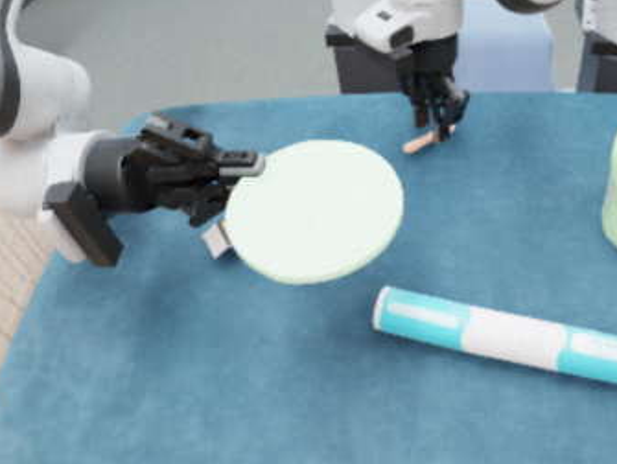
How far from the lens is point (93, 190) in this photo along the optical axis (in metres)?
0.449

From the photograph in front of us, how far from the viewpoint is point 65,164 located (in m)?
0.443

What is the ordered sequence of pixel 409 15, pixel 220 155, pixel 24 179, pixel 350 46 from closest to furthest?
pixel 220 155, pixel 24 179, pixel 409 15, pixel 350 46

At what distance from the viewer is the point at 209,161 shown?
0.428 meters

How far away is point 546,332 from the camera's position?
432 millimetres

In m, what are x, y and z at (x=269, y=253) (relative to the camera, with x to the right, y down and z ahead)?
(-0.028, 0.015, 0.373)

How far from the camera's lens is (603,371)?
40.3cm

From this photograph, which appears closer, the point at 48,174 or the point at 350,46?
the point at 48,174

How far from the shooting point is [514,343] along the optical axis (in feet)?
1.443

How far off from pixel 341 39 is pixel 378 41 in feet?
1.393

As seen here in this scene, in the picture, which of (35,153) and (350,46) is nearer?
(35,153)

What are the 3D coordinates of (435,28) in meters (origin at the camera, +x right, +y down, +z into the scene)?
(0.136, -0.227, 0.520)

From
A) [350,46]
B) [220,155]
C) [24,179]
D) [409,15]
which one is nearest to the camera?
[220,155]

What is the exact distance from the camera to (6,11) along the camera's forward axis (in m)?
0.397

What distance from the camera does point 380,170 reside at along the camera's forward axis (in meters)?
0.407

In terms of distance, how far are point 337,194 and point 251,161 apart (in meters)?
0.080

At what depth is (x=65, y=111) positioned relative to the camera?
1.599 feet

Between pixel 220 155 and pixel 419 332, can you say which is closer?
pixel 220 155

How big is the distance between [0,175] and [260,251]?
12.66 inches

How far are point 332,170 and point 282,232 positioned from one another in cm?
7.2

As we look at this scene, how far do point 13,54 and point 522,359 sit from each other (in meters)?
0.563

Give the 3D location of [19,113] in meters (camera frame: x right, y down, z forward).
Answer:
(-0.283, -0.109, 0.430)

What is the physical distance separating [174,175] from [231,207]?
6.9cm
